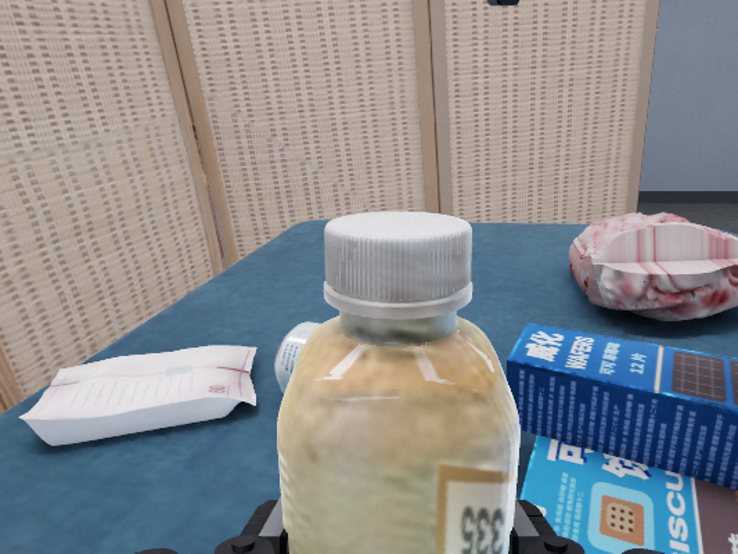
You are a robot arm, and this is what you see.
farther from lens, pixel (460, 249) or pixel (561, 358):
pixel (561, 358)
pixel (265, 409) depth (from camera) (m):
0.430
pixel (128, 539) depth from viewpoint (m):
0.320
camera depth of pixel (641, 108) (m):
1.182
